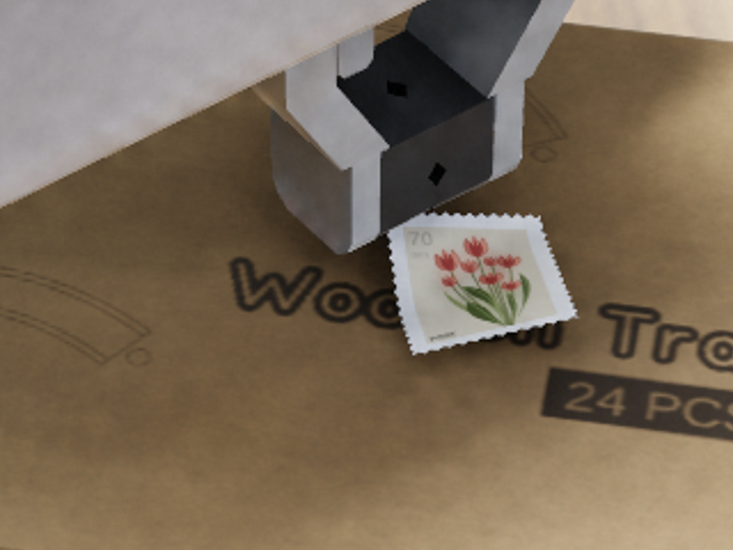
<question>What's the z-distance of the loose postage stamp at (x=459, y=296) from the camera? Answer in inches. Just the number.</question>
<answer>22</answer>
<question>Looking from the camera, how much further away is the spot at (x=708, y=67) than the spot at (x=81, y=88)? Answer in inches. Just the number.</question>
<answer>4</answer>
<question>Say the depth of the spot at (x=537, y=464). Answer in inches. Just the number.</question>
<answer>22</answer>
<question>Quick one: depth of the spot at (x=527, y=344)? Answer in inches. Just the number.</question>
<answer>22</answer>
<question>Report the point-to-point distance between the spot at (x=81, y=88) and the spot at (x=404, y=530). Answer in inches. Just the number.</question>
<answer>3</answer>
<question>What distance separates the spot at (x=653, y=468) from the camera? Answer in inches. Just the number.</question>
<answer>22</answer>
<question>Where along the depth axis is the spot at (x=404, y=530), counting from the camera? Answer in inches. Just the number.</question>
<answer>21</answer>
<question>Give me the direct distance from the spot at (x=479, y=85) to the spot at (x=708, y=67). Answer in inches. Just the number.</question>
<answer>2</answer>
